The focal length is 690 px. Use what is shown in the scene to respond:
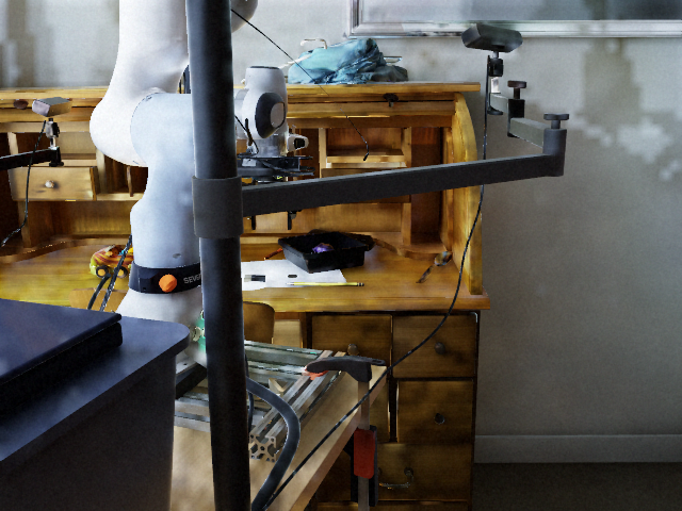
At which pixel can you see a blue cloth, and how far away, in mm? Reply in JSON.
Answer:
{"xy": [358, 62], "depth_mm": 1658}

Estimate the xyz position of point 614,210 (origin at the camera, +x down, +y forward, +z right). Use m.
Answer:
(-0.131, 2.004, 0.789)

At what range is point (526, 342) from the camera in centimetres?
212.1

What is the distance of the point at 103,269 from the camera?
5.259 ft

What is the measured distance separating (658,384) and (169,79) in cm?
180.0

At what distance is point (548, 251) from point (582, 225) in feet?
0.402

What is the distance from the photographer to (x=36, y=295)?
4.928ft

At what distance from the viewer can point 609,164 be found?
1.968 m

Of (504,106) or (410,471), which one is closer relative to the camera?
(504,106)

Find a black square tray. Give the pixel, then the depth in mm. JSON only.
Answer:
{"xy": [295, 253], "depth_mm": 1626}

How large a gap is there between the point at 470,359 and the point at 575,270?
72.8 cm

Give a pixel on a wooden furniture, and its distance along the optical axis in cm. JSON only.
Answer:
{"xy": [366, 110], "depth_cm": 165.1}

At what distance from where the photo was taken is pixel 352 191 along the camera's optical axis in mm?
649

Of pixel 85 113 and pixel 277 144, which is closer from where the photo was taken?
pixel 277 144

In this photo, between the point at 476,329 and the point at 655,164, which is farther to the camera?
the point at 655,164

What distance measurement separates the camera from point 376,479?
3.467 feet

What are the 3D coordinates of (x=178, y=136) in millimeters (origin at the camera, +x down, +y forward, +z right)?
(-158, 926, -217)

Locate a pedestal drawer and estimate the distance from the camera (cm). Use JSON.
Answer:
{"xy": [420, 416], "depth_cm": 152.6}

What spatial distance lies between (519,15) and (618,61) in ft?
1.005

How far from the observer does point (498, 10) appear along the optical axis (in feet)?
6.030

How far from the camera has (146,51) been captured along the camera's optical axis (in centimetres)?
94.8
